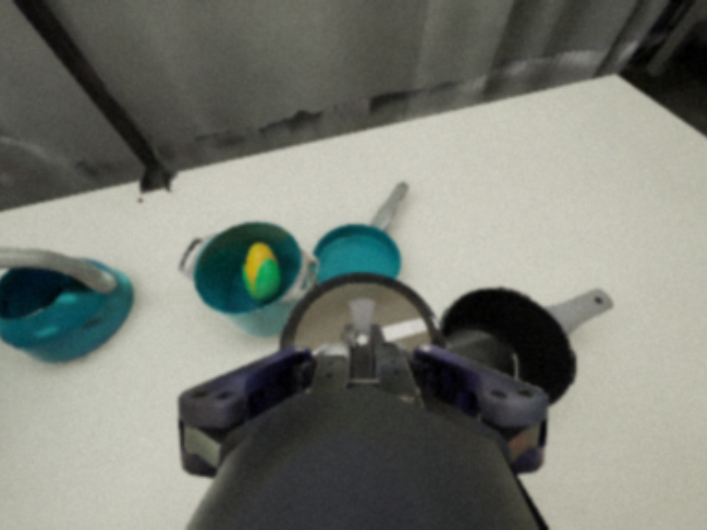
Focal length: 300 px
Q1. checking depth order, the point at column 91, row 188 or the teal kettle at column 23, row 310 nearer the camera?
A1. It's the teal kettle at column 23, row 310.

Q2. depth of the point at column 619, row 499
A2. It's 271 mm away.

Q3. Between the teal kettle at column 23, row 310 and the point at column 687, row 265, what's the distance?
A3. Around 849 mm.

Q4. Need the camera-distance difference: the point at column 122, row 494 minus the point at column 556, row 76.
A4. Just about -656 mm.

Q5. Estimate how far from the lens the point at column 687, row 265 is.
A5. Maybe 392 mm.

